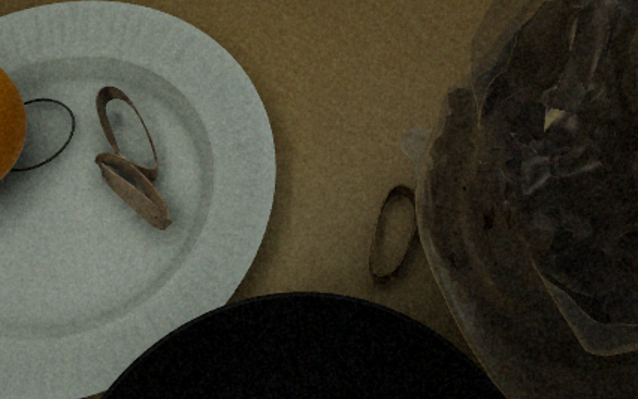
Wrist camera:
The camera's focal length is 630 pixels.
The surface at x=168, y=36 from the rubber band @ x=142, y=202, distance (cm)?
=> around 9.9 centimeters
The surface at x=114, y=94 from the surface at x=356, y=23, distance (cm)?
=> around 14.9 centimeters
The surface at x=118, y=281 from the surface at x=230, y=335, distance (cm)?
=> around 9.1 centimeters
